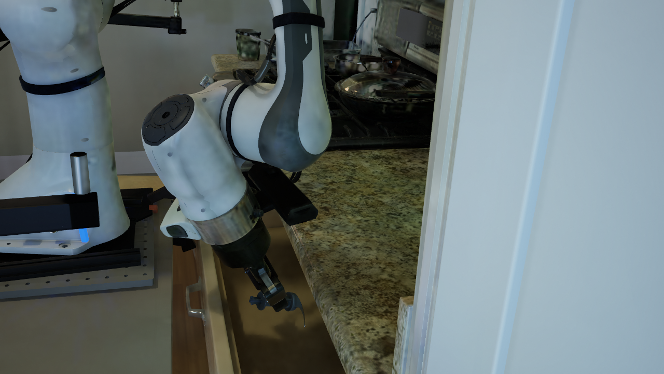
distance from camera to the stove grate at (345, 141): 137.4cm
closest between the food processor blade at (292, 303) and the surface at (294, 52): the surface at (294, 52)
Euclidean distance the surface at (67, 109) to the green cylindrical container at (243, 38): 145.5cm
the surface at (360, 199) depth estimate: 112.4cm
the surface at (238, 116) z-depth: 72.2cm
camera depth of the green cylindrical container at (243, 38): 223.3cm
